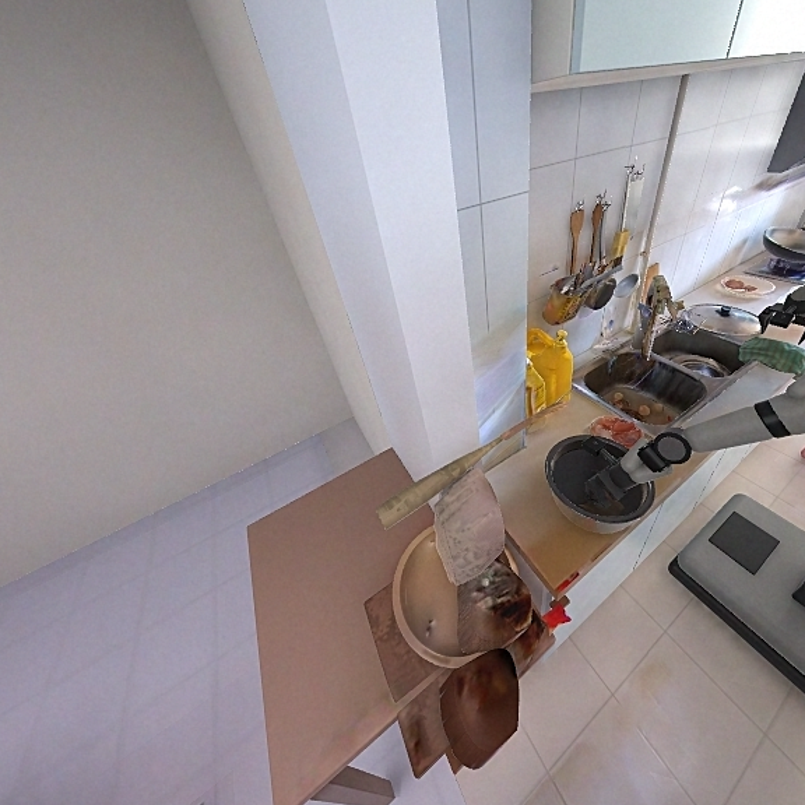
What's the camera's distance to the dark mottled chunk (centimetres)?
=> 71.8 cm.
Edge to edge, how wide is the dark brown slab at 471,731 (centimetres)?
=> 14.8 cm.
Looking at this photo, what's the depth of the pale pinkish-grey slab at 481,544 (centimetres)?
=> 66.8 cm.
